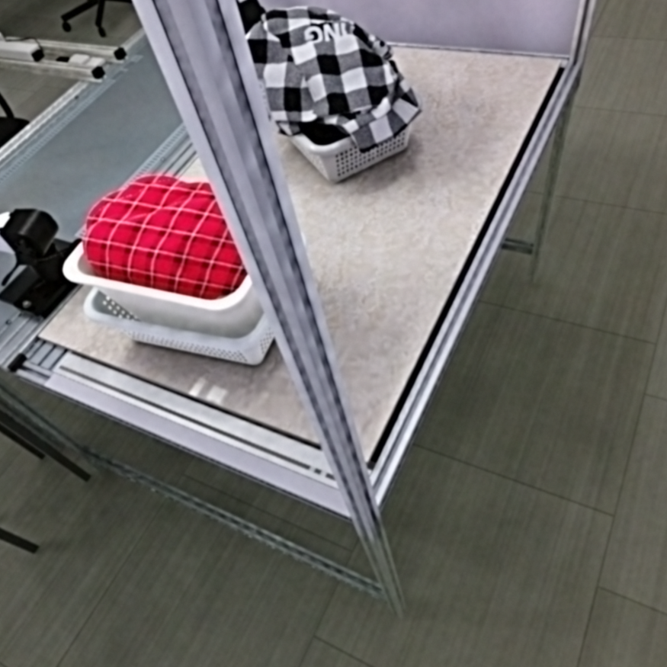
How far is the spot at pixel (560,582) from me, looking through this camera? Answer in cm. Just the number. 128.4
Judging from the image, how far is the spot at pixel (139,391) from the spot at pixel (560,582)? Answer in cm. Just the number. 110.9
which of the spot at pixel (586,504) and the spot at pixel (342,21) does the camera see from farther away spot at pixel (586,504)
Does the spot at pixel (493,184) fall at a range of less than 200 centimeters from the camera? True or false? true
